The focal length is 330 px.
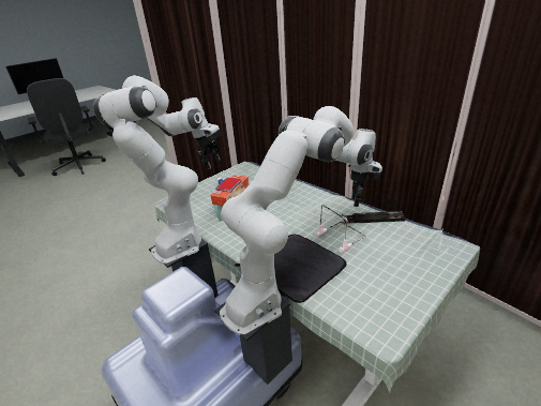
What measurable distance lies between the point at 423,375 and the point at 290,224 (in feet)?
3.268

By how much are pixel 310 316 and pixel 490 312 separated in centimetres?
140.7

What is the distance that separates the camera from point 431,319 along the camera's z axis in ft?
3.630

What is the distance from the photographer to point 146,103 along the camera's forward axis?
106.3cm

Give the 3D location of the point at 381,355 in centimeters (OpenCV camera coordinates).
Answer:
(32.3, 44.2, 99.3)

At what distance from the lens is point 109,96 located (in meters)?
1.072

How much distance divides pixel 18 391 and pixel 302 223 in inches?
67.82

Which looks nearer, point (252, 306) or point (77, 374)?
point (252, 306)

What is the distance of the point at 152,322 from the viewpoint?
3.904 feet

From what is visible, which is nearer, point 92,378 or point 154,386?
point 154,386

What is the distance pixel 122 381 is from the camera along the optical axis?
52.47 inches

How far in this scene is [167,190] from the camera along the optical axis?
1292 millimetres

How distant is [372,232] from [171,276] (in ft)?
2.831

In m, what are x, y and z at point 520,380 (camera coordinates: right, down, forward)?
(1.174, 0.838, 1.641)

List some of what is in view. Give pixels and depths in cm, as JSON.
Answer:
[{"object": "wire rack stand", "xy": [319, 231], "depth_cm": 148.9}, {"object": "black folded stand", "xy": [387, 217], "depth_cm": 154.4}]

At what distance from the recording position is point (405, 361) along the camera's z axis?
1.014 metres

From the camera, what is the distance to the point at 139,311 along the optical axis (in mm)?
1240
